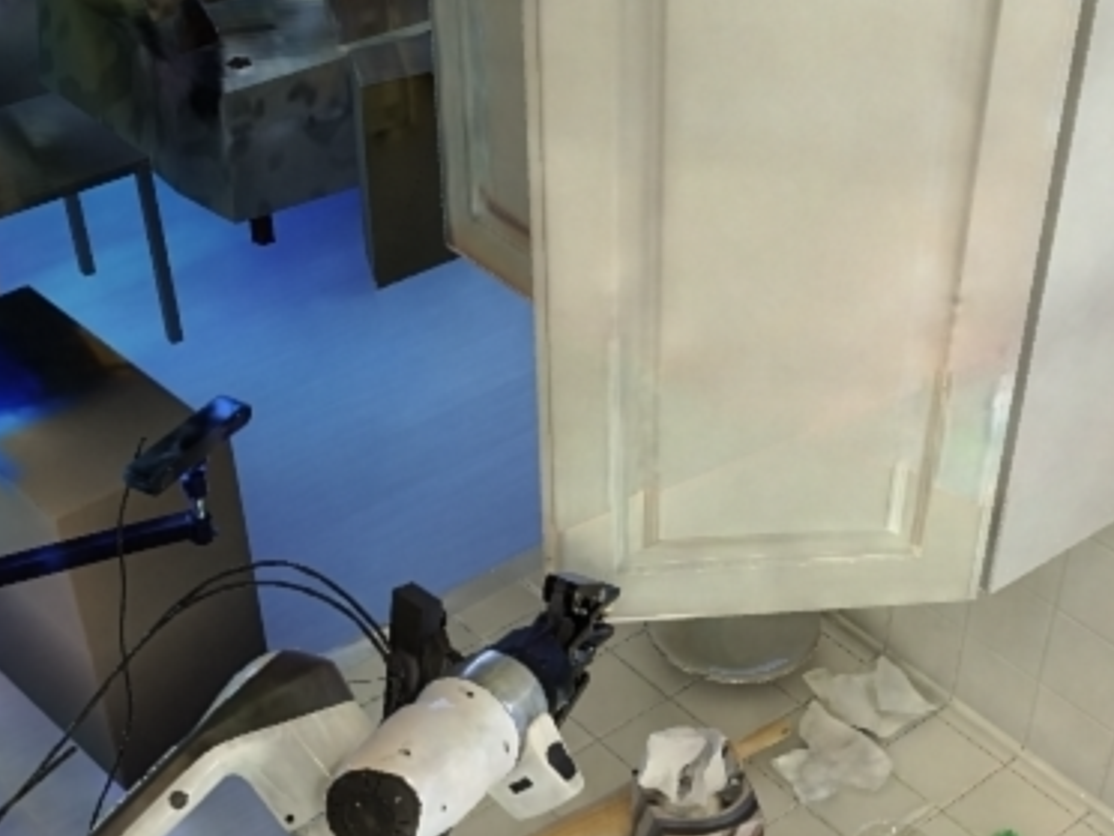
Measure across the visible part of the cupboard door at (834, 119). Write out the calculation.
True size ≈ 37.3 cm
Edge pixels: (527, 118), (1059, 121)
Size in pixels = √((1059 − 527)² + (121 − 118)²) = 532 px
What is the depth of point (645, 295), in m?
1.350
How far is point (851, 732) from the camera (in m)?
2.144
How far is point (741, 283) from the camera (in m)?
1.349
